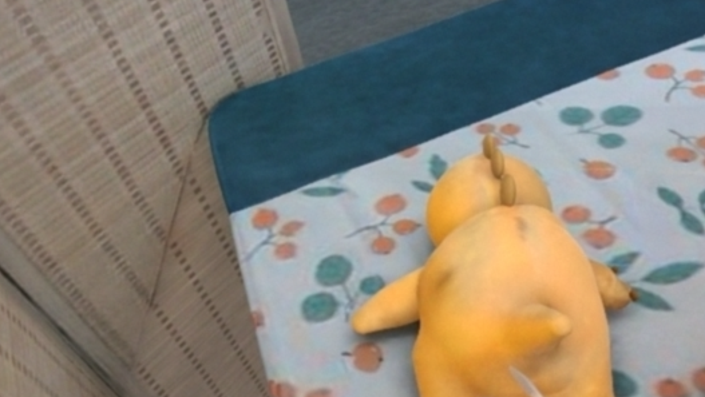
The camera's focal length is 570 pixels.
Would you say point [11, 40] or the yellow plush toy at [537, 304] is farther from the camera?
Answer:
Point [11, 40].
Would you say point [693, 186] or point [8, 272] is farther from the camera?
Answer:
Point [8, 272].
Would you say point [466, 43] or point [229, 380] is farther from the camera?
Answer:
Point [229, 380].
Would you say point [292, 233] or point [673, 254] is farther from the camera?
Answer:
Point [292, 233].
